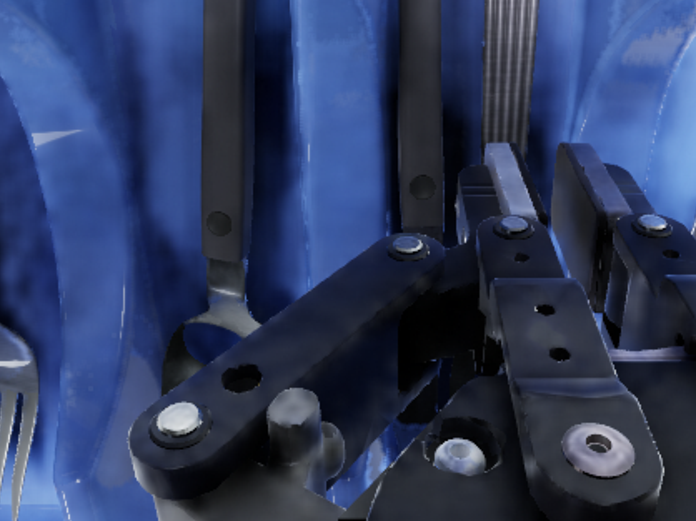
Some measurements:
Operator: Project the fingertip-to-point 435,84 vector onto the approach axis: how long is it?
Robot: 1.5 cm.
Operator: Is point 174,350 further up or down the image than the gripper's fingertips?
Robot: Down.
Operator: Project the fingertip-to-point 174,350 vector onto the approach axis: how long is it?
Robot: 1.6 cm.
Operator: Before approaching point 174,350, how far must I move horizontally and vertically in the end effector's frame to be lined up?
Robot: Left by 9.6 cm, then down by 6.2 cm.
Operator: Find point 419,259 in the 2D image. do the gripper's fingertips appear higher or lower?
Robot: Higher.
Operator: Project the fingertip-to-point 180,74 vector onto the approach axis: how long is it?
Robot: 2.2 cm.
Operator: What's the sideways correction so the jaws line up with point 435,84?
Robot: Left by 2.3 cm.
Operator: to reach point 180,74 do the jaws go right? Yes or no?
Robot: No.
